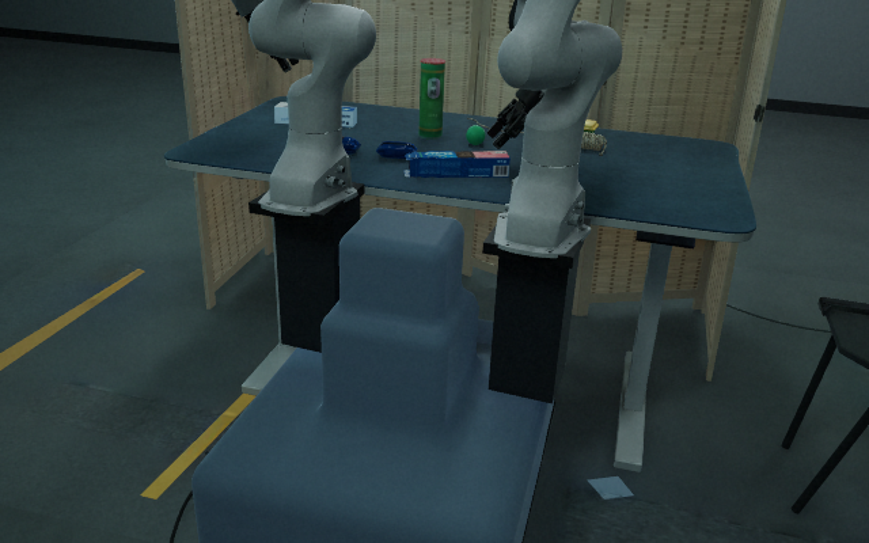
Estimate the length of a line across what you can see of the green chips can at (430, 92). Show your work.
Physical span ≈ 20.1 cm
Endpoints: (429, 139), (432, 63)
Apparent span = √((432 − 429)² + (139 − 63)²) = 76 px
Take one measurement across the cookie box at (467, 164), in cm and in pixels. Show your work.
Physical span ≈ 23.7 cm
Endpoints: (409, 164), (509, 164)
Apparent span = 509 − 409 = 100 px
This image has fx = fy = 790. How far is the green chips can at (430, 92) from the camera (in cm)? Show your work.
Distance from the camera = focal length × physical span ÷ apparent span = 790 × 20.1 ÷ 76 = 208.9 cm
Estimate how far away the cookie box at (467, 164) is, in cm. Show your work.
Distance from the camera = focal length × physical span ÷ apparent span = 790 × 23.7 ÷ 100 = 187.2 cm
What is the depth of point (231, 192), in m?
2.771
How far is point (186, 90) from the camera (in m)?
2.378
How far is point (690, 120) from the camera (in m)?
2.518
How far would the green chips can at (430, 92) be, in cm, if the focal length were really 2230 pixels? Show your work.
Distance from the camera = focal length × physical span ÷ apparent span = 2230 × 20.1 ÷ 76 = 589.8 cm
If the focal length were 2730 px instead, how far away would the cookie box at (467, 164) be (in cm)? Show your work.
Distance from the camera = focal length × physical span ÷ apparent span = 2730 × 23.7 ÷ 100 = 647.0 cm
